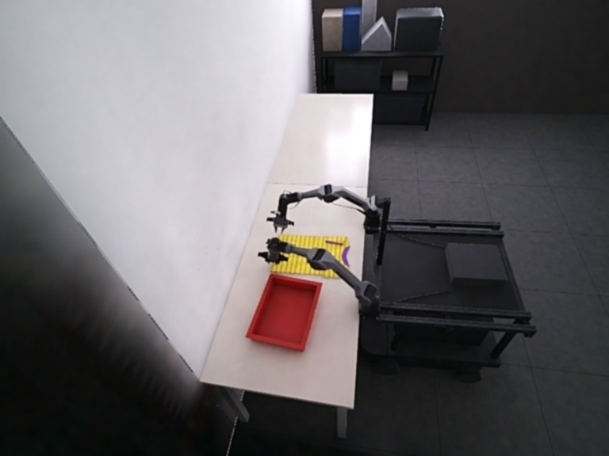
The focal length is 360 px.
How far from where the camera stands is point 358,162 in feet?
8.63

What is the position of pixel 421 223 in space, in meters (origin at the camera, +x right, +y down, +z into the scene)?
(0.707, -0.026, 2.168)

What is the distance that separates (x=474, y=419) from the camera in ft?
6.92

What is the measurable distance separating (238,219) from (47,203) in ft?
4.02

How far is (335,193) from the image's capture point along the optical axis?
195.7 cm

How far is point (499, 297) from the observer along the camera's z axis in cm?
181.3

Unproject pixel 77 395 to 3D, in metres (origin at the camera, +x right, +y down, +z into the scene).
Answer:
(-0.575, 0.425, 0.908)

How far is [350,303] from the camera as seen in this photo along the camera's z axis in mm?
1842

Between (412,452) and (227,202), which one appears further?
(412,452)

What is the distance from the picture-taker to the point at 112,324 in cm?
102.1

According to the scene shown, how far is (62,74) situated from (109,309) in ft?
1.98

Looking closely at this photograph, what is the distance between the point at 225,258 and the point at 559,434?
211.4 cm

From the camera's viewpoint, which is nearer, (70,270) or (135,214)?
(70,270)

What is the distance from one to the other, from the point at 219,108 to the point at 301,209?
896 mm

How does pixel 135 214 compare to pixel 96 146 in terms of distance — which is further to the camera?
pixel 135 214

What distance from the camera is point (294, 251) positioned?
1716mm

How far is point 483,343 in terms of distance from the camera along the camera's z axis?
216.0cm
